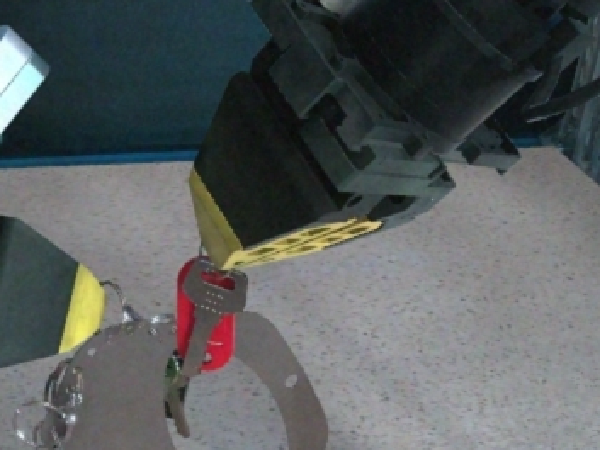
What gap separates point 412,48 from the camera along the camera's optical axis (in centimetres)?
36.2

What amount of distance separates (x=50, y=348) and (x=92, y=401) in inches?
2.12

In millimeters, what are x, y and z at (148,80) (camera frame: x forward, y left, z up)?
(1022, 130, 124)

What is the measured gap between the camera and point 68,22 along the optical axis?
0.975 m

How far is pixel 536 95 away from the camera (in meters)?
0.354

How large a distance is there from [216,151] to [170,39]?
2.064 feet

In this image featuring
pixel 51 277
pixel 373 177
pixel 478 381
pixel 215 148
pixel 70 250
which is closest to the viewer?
pixel 373 177

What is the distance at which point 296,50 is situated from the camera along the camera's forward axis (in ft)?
1.172

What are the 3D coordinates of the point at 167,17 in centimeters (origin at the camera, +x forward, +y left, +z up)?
(100.1, 11.1, 17.4)

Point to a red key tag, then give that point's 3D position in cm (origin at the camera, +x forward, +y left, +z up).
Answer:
(201, 308), at (44.7, 3.7, -3.1)

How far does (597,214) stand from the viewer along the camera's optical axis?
3.334 ft

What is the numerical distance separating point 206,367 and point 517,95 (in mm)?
752

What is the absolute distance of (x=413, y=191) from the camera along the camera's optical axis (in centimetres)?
38.8

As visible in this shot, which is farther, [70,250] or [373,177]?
[70,250]

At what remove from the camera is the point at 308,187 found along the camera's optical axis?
0.381 meters

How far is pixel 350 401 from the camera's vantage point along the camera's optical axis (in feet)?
2.433

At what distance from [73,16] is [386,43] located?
65.4cm

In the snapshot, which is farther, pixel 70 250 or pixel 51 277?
pixel 70 250
